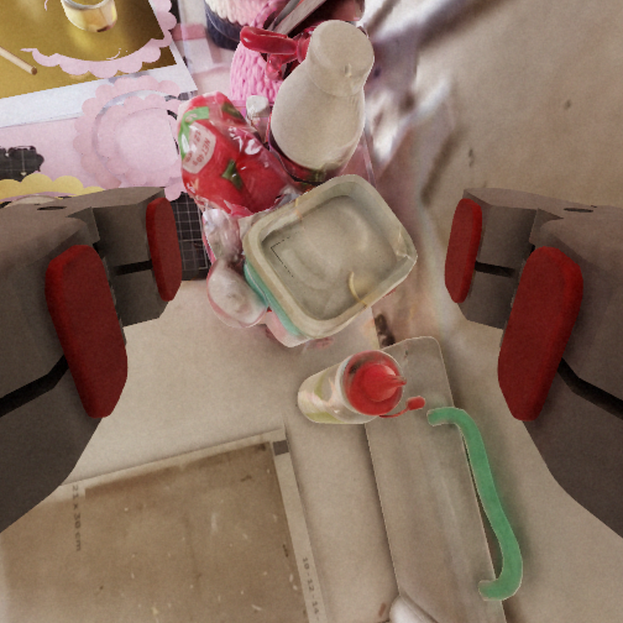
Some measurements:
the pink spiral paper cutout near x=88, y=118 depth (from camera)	15.1 in
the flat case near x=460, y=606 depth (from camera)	9.5 in
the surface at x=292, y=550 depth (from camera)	12.1 in
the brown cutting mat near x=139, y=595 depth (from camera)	10.7 in
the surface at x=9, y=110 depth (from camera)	14.5 in
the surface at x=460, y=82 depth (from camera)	10.0 in
